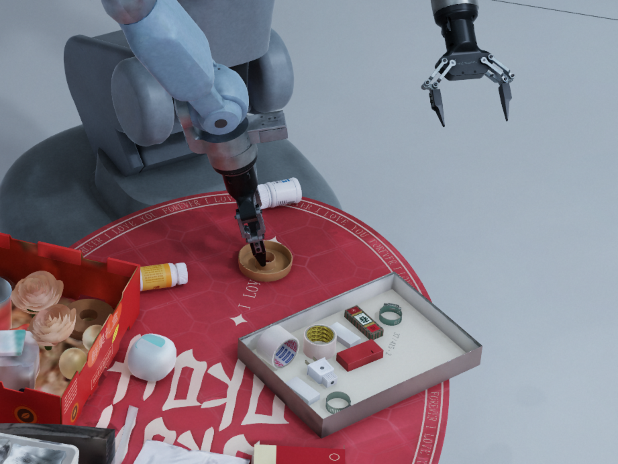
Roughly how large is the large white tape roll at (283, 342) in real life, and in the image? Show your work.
Physical size ≈ 5.4 cm
Edges: (266, 361), (289, 332)
Size in the image = √((289 - 266)² + (361 - 332)²) = 37 px
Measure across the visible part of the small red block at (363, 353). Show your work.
Physical size ≈ 6.7 cm
Edges: (338, 363), (380, 347)
Size in the image = √((380 - 338)² + (363 - 347)²) = 45 px
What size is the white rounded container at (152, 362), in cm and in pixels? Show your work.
Physical size ≈ 7.0 cm
Edges: (128, 351), (175, 363)
Size in the image = √((175 - 128)² + (363 - 351)²) = 49 px
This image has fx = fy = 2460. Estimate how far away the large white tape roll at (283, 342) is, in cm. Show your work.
Distance from the camera = focal length · physical size / size in the image = 2460 · 5.4 / 37 = 359.0 cm
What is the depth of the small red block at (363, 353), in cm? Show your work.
Distance from the camera = focal length · physical size / size in the image = 2460 · 6.7 / 45 = 366.3 cm
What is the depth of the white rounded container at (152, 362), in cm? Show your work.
Distance from the camera = focal length · physical size / size in the image = 2460 · 7.0 / 49 = 351.4 cm
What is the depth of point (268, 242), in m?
3.803
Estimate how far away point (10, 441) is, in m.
3.293
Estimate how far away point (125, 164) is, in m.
4.072
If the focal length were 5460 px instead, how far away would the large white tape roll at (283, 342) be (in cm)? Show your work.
Distance from the camera = focal length · physical size / size in the image = 5460 · 5.4 / 37 = 796.9 cm
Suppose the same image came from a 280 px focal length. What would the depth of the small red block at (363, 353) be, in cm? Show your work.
Distance from the camera = focal length · physical size / size in the image = 280 · 6.7 / 45 = 41.7 cm
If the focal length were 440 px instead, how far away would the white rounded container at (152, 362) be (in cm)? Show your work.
Distance from the camera = focal length · physical size / size in the image = 440 · 7.0 / 49 = 62.9 cm
